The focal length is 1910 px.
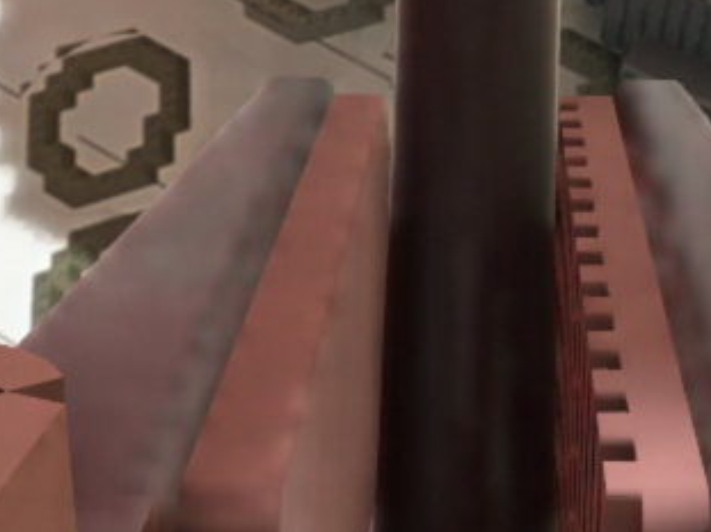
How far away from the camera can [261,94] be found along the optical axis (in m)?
0.105

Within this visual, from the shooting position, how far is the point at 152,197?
11.27 inches

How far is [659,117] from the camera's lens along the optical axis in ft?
0.323

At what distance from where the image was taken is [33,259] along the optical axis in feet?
0.922

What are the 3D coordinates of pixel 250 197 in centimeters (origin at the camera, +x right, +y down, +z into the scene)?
(-0.5, -0.3, 8.4)

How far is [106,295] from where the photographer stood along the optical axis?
0.071 metres

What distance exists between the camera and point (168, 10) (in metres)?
0.304

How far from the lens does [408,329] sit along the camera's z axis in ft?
0.345

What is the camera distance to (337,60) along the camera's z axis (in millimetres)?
299

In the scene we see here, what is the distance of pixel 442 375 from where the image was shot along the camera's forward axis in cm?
10.2
